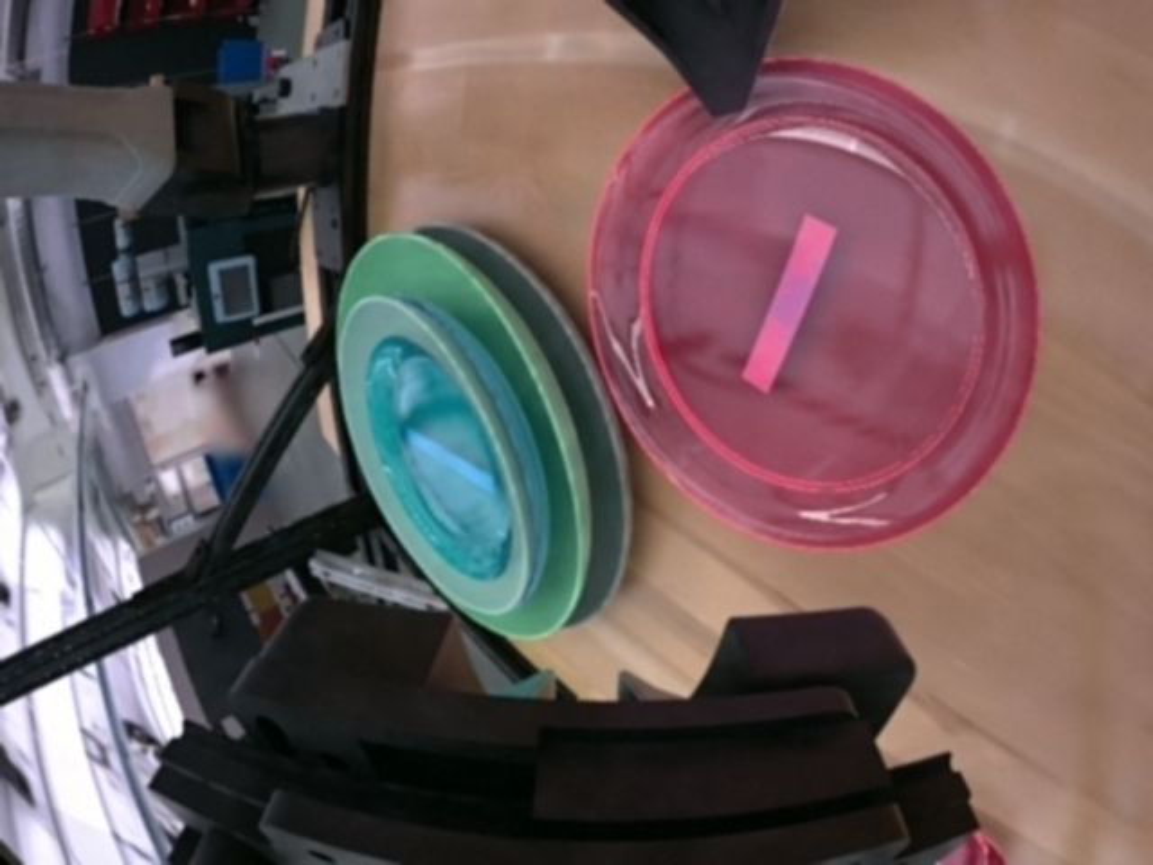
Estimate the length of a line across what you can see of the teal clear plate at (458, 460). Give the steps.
Real size ≈ 15.9 cm
Opposite edges: (385, 337), (495, 579)
Size in pixels = sqrt((495 - 385)^2 + (579 - 337)^2) = 266 px
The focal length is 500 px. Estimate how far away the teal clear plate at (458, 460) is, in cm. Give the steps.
Distance from the camera = focal length * real size / size in pixels = 500 * 15.9 / 266 = 29.9 cm
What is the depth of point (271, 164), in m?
0.259
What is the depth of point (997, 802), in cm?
12.8
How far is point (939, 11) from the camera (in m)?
0.077
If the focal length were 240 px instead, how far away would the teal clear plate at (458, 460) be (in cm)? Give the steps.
Distance from the camera = focal length * real size / size in pixels = 240 * 15.9 / 266 = 14.3 cm
